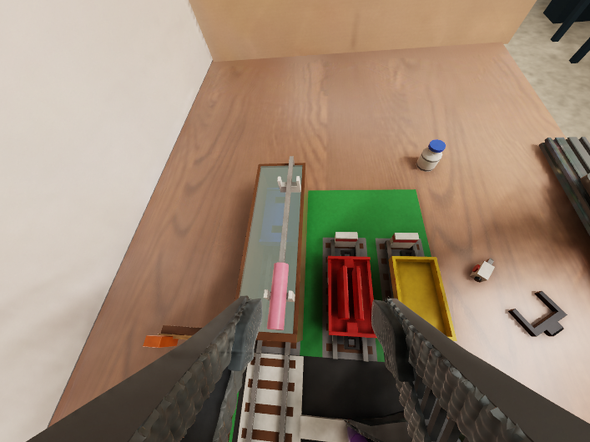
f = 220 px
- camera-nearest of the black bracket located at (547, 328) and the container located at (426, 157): The black bracket.
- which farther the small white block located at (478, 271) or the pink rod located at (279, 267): The small white block.
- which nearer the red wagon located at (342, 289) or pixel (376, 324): Pixel (376, 324).
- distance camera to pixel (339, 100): 52.6cm.
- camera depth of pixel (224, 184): 44.7cm.
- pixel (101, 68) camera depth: 34.4cm.
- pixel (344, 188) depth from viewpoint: 41.2cm.
